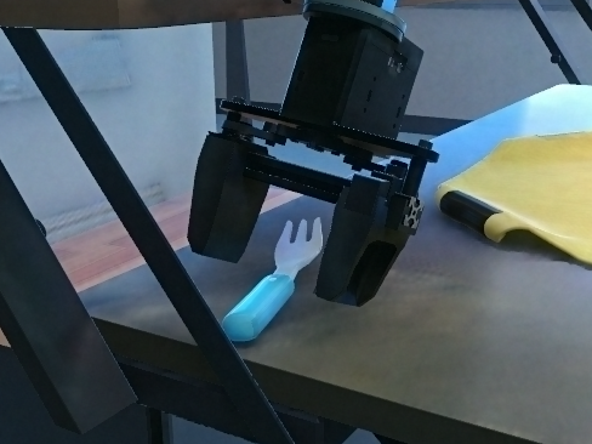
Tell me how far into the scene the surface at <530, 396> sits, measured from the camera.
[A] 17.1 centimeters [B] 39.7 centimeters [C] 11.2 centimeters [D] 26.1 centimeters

[D]

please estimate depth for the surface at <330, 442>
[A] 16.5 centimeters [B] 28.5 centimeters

[B]

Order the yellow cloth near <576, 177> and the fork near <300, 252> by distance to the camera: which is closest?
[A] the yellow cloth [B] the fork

[B]

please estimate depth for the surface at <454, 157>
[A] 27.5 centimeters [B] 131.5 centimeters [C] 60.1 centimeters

[C]

